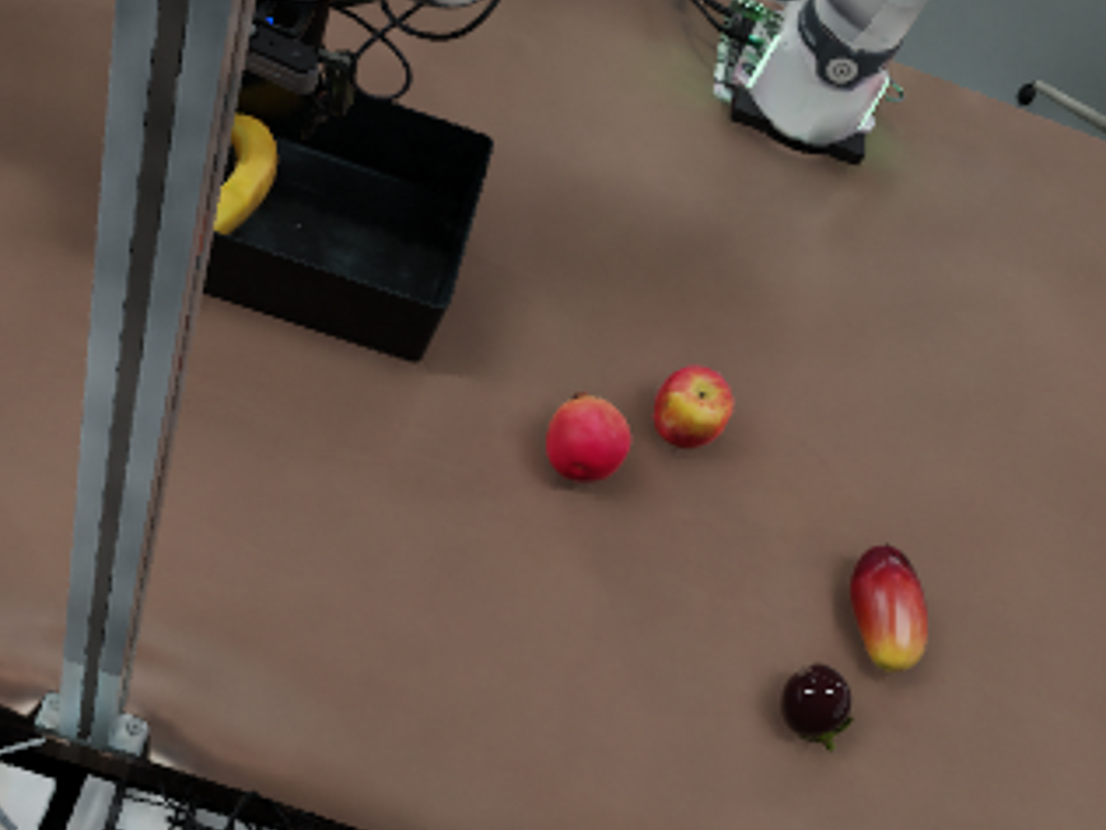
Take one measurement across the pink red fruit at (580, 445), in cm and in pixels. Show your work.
Actual size ≈ 7.9 cm
Edges: (556, 470), (617, 410)
Apparent size = √((617 − 556)² + (470 − 410)²) = 86 px
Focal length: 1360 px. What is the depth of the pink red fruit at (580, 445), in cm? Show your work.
Distance = focal length × actual size / apparent size = 1360 × 7.9 / 86 = 124.9 cm
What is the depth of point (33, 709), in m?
1.025
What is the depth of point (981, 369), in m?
1.528
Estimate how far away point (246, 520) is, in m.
1.163
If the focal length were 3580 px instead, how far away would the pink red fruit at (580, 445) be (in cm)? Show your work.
Distance = focal length × actual size / apparent size = 3580 × 7.9 / 86 = 328.9 cm
